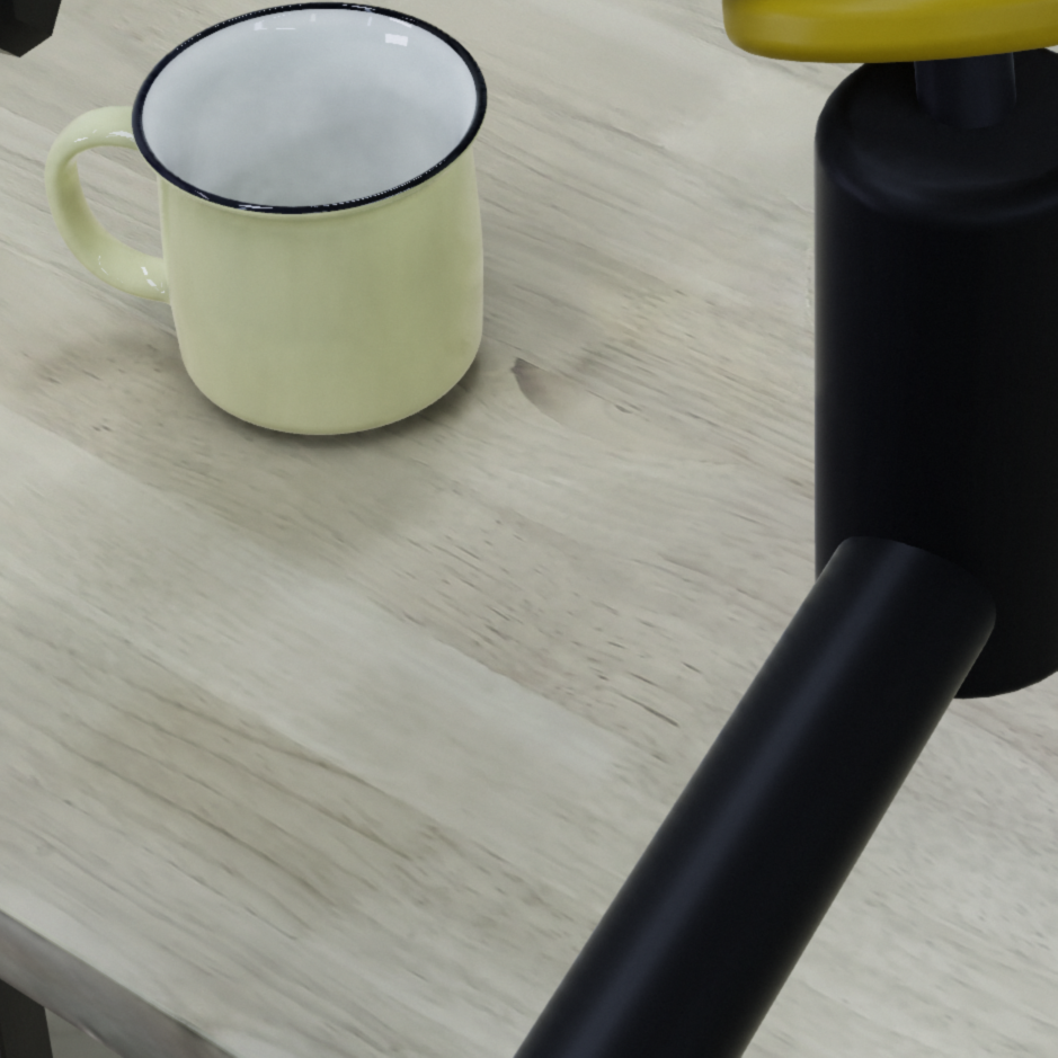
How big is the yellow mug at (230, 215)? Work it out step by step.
Physical size ≈ 12.4 cm
Endpoints: (50, 212), (481, 221)
Size in the image = √((481 − 50)² + (221 − 212)²) = 431 px
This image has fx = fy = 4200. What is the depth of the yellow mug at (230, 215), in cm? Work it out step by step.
Depth = focal length × physical size ÷ size in the image = 4200 × 12.4 ÷ 431 = 120.8 cm
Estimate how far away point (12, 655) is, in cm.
110.0
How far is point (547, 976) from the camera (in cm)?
100.1
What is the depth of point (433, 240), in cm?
112.0
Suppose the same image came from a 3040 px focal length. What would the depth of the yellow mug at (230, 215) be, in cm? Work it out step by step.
Depth = focal length × physical size ÷ size in the image = 3040 × 12.4 ÷ 431 = 87.5 cm
